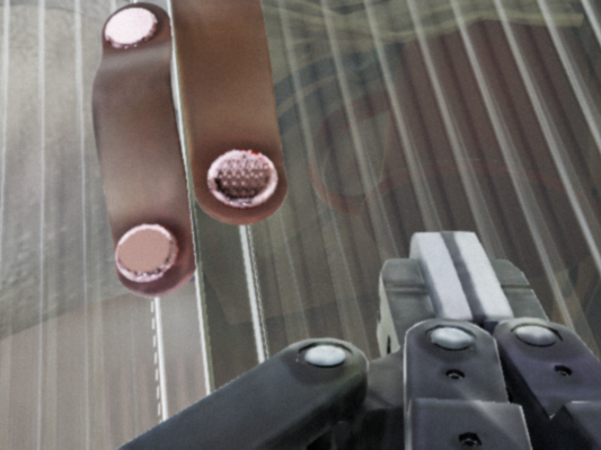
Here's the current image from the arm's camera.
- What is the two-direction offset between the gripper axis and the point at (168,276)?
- Left: 2.2 in, down: 0.6 in.
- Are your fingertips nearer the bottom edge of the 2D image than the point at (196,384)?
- No.
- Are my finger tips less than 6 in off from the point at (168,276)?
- Yes.
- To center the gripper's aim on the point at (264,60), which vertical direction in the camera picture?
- Up.
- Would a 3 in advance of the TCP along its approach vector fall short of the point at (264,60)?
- No.
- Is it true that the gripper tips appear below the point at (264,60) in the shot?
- Yes.
